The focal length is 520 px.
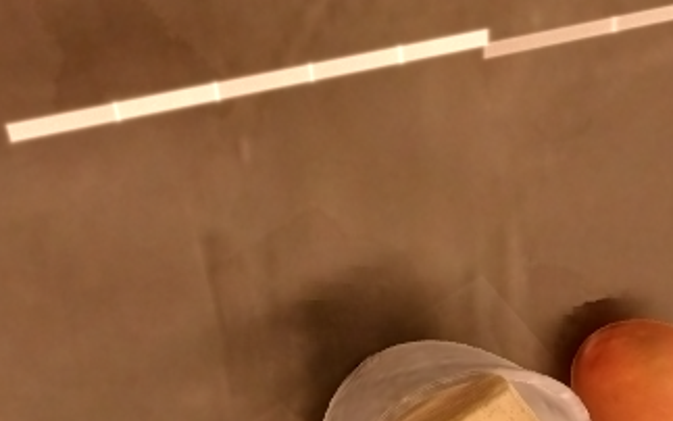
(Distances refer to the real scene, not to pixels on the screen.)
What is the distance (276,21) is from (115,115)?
77 millimetres

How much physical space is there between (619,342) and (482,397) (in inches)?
5.74

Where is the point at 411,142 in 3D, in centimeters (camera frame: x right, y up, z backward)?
(3.2, 3.3, -25.7)

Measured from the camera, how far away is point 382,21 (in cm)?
23.1

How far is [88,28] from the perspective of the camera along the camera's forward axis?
0.606 ft

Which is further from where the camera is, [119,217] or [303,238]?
[303,238]

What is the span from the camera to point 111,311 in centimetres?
22.7

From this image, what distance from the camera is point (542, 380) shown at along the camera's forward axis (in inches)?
9.22

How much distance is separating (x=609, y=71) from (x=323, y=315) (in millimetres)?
187

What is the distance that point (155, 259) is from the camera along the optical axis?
22.7 cm

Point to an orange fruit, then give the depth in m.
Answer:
[663, 380], 0.291 m

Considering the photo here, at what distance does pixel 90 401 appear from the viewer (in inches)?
9.35

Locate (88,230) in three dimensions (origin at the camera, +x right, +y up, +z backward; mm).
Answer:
(-108, -9, -210)

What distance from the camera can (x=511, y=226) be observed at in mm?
296

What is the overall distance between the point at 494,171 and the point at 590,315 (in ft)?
0.39

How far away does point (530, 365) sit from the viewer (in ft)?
1.10
